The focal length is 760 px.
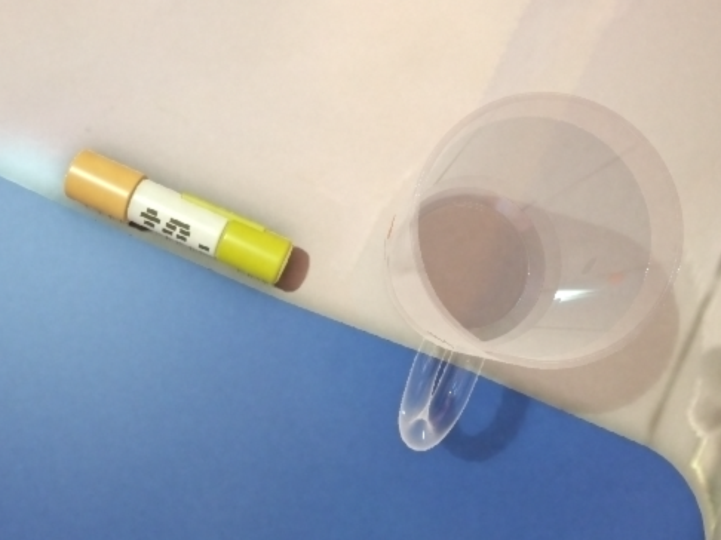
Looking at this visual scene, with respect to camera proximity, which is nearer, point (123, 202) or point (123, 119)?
point (123, 202)

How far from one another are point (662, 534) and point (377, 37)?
0.813 ft

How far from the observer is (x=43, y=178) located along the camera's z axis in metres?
0.32

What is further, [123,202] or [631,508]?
[631,508]

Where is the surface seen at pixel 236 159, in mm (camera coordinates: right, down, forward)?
(-54, -48, 330)

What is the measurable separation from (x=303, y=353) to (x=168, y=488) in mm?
78

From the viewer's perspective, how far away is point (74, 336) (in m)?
0.31

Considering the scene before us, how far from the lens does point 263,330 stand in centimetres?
31.8

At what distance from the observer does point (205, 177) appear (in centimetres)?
32.8

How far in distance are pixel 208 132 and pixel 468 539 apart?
0.673 ft

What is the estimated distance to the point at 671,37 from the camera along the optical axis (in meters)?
0.35

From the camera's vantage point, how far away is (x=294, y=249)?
0.33m

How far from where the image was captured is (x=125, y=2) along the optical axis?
1.089ft

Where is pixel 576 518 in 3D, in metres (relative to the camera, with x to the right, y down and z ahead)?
(0.092, 0.105, 0.322)

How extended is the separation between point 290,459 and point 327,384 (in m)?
0.03

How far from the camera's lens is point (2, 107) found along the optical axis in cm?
32.4

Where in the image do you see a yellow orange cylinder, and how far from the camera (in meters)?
(134, 189), 0.304 meters

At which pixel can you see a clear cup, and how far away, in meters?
(557, 238), 0.230 meters
